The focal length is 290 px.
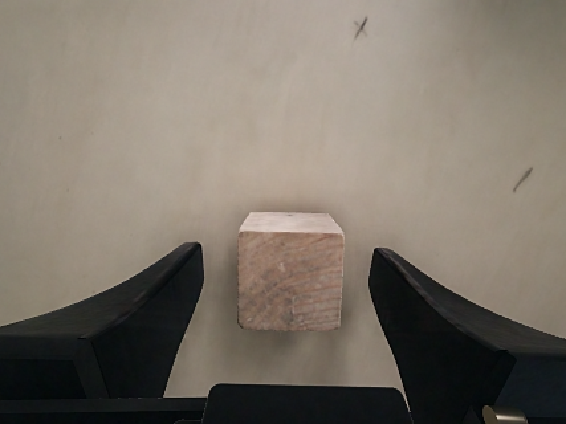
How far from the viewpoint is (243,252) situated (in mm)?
103

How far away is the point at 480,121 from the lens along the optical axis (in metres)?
0.134

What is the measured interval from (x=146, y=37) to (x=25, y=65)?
0.183ft

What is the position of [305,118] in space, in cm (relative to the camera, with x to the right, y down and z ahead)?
(1.1, -4.3, 13.5)

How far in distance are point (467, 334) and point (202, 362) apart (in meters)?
0.136

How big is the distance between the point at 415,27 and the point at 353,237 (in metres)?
0.099

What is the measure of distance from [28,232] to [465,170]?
0.705 ft

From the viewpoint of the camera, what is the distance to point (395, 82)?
132 mm

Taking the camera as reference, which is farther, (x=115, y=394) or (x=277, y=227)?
(x=277, y=227)

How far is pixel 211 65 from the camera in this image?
13.1cm

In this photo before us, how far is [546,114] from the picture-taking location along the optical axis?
5.26 inches

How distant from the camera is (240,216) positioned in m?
0.143

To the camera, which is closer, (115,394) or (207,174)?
(115,394)

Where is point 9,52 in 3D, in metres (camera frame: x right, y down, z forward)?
(-0.121, -0.071, 0.131)

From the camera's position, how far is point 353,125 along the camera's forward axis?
0.443 feet

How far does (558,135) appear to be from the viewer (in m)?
0.135

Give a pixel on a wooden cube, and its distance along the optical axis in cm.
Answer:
[290,290], 10.5 cm

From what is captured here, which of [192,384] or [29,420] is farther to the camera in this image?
[192,384]
